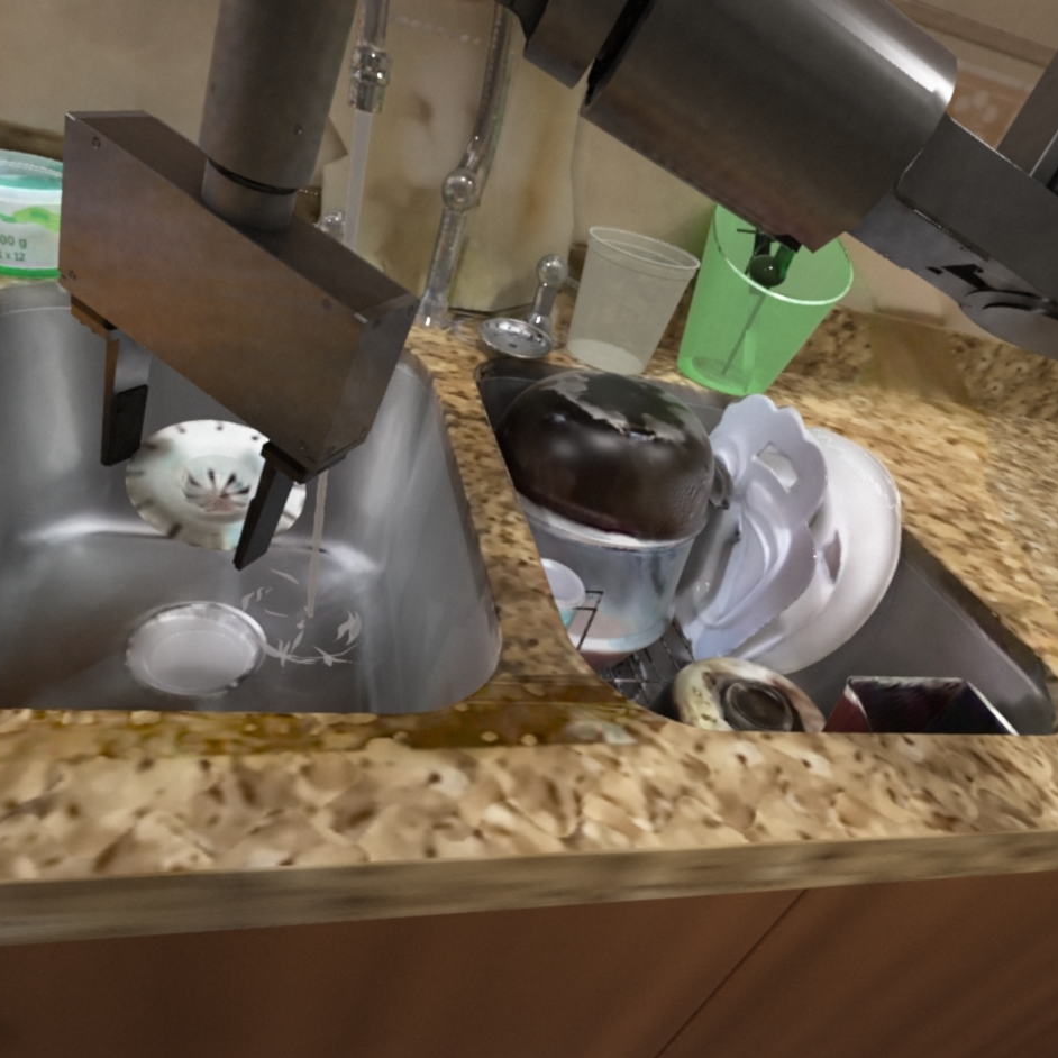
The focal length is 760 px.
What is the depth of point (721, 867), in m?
0.336
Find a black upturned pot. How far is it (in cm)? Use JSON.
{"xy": [610, 465], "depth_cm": 60.0}
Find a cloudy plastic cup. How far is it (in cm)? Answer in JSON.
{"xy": [648, 276], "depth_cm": 69.0}
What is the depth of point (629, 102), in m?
0.233
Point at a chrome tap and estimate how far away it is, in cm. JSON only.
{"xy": [468, 188], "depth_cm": 67.1}
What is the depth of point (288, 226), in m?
0.331
